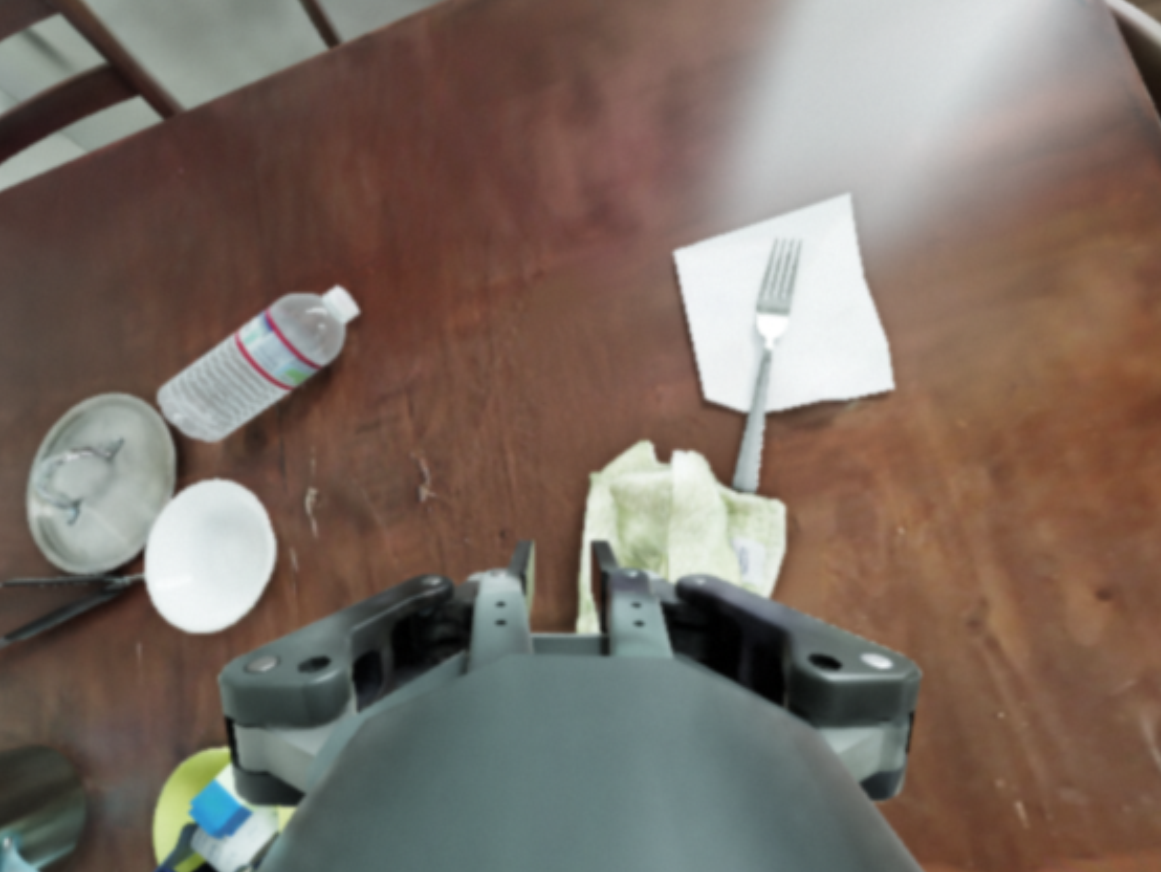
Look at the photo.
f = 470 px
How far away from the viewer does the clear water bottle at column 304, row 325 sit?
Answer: 40.8 cm
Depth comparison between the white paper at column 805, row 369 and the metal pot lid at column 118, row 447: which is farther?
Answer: the metal pot lid
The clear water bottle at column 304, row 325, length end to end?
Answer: 17.8 cm
